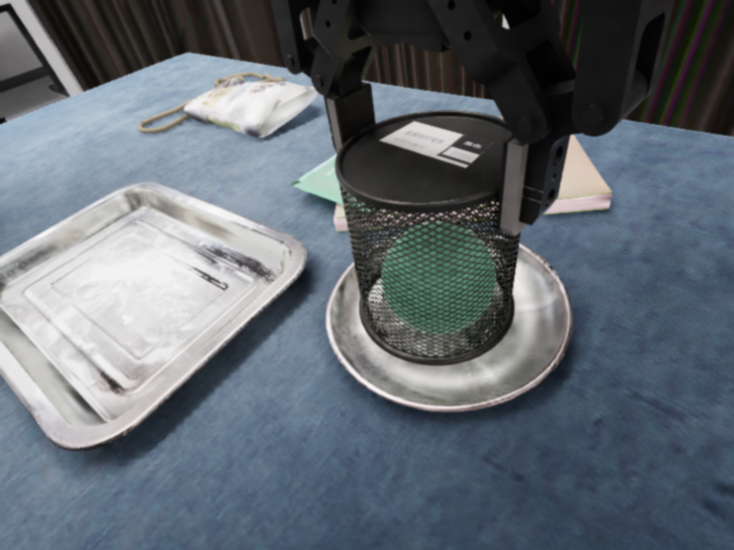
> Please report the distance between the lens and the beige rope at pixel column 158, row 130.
54 cm.
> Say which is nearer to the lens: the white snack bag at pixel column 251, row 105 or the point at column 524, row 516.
The point at column 524, row 516.
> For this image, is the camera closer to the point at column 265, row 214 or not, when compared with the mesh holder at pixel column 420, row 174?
No.
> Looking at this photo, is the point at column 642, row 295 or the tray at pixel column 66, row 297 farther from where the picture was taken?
The tray at pixel column 66, row 297.
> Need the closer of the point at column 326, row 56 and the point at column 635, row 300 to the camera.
The point at column 326, row 56.
